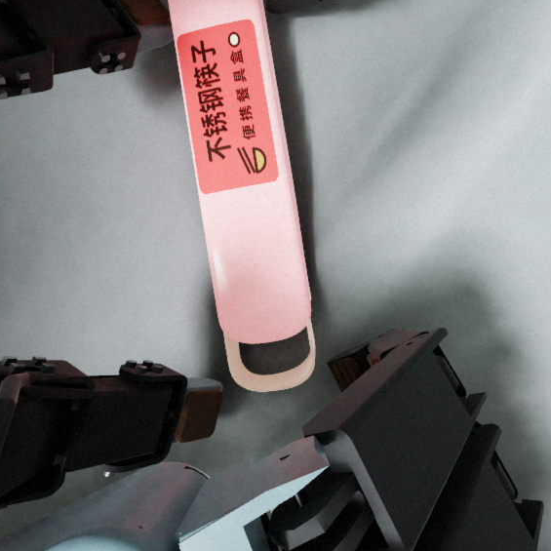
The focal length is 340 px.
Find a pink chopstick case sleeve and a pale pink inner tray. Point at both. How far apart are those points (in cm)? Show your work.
Pink chopstick case sleeve: at (252, 269), depth ≈ 14.2 cm
Pale pink inner tray: at (289, 376), depth ≈ 15.1 cm
Gap across the image ≈ 5.1 cm
Depth gap = 15.1 - 14.2 = 0.9 cm
Distance = √(gap across the image² + depth gap²) = √(5.1² + 0.9²) = 5.2 cm
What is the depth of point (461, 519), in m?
0.063
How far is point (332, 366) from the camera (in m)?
0.150
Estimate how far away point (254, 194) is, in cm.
14.3
